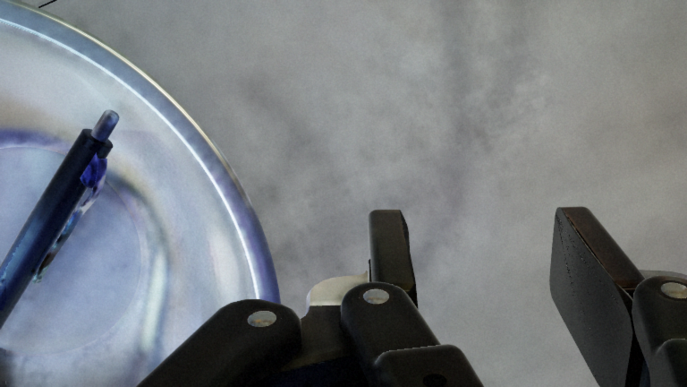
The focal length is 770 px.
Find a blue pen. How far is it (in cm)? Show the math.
Position in the image: (19, 275)
Edges: (34, 206), (72, 230)
Span in pixels = √((72 - 34)² + (230 - 206)²) = 45 px
Real span ≈ 1.5 cm
Depth = focal length · real span / span in pixels = 770 · 1.5 / 45 = 25.7 cm
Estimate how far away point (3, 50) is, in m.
0.242
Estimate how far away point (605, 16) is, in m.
0.276
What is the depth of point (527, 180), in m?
0.290
